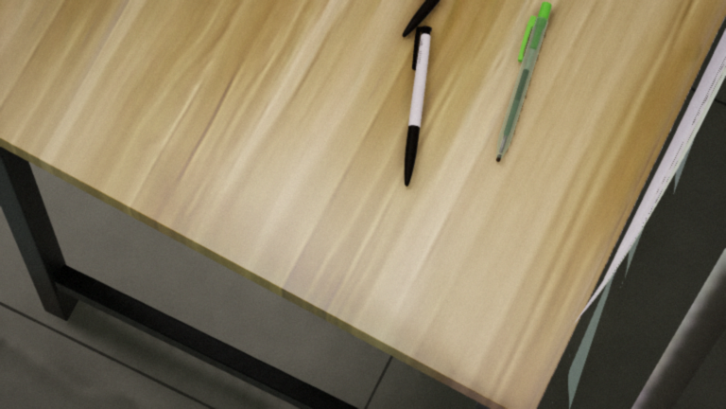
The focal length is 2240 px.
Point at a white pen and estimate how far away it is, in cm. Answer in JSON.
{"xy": [420, 69], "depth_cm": 186.0}
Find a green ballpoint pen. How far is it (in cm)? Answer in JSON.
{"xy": [510, 115], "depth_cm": 184.7}
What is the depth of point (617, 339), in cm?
256.6
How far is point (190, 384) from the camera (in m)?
2.539
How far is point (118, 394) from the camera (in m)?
2.534
